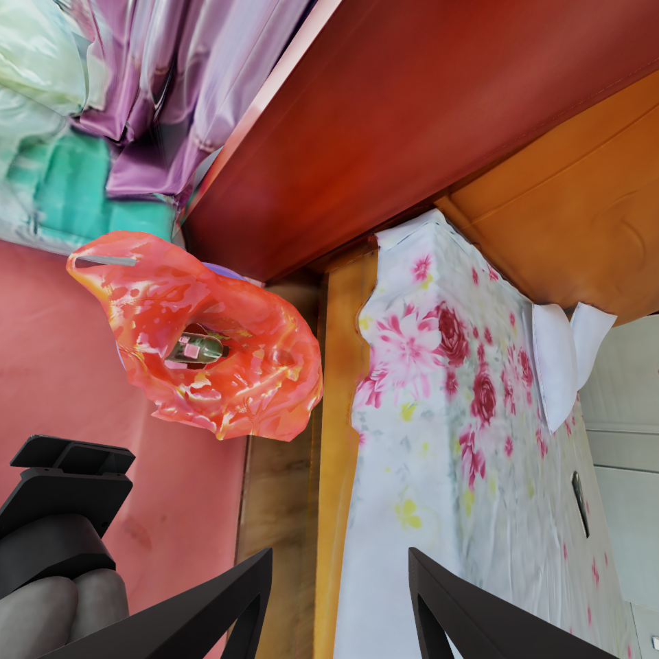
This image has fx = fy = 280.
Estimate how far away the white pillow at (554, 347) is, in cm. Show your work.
Actual span ≈ 42.6 cm
Edges: (548, 304), (564, 420)
Apparent span = √((564 - 548)² + (420 - 304)²) = 117 px
Depth = focal length × actual span / apparent span = 280 × 42.6 / 117 = 101.9 cm
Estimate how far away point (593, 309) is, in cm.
133.1
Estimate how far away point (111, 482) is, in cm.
20.9
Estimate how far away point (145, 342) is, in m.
0.432
